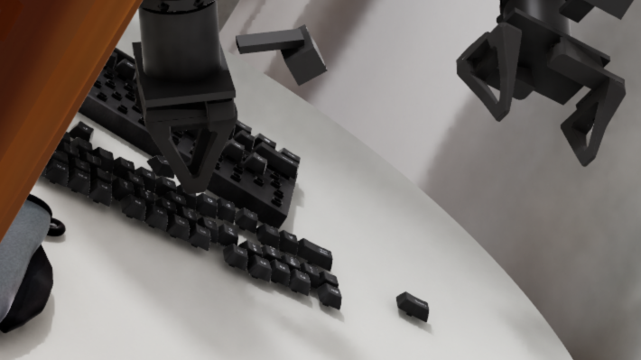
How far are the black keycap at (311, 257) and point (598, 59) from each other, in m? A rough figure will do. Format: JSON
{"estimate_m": 0.3}

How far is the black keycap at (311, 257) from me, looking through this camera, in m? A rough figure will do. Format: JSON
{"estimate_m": 1.6}

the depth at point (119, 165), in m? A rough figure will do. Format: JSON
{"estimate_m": 1.6}

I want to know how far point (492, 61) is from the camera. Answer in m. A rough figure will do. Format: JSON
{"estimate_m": 1.7}

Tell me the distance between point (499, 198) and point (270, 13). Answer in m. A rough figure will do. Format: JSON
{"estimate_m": 1.2}

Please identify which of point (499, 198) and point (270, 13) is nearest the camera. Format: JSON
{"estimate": "point (499, 198)"}

